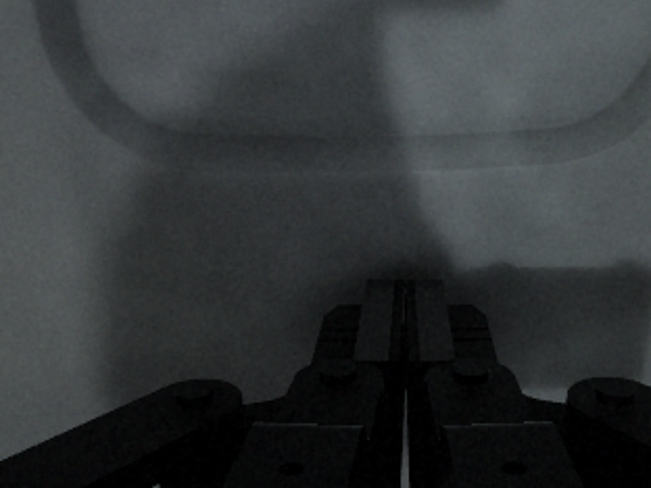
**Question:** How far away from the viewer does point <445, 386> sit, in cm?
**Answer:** 11.2

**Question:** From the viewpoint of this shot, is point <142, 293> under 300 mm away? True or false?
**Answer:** true

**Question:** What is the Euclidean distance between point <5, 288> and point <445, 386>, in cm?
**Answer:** 9.2

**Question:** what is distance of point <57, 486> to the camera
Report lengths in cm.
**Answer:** 9.4

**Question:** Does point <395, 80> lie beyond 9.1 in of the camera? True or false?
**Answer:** false

